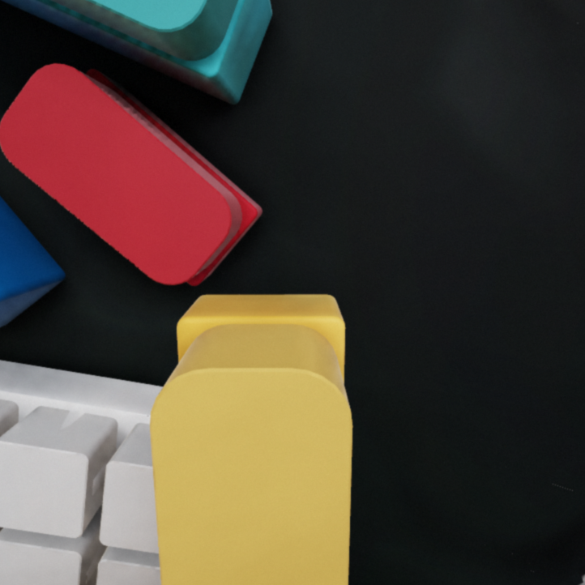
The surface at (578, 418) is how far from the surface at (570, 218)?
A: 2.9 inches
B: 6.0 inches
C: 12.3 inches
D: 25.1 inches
A

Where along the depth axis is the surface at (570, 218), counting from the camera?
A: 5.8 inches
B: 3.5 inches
A

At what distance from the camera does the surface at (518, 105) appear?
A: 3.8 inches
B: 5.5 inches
B

